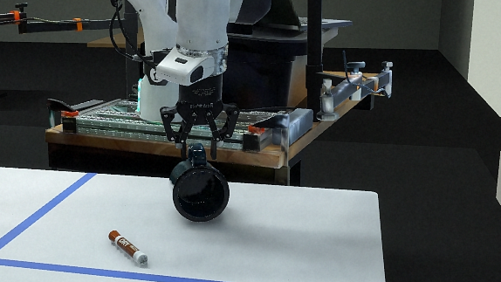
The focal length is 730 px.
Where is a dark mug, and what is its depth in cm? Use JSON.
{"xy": [206, 201], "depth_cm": 139.2}
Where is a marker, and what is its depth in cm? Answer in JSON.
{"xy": [140, 255], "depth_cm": 113.1}
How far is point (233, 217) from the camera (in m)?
1.346
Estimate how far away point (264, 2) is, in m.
1.247
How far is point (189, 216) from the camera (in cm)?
131.6
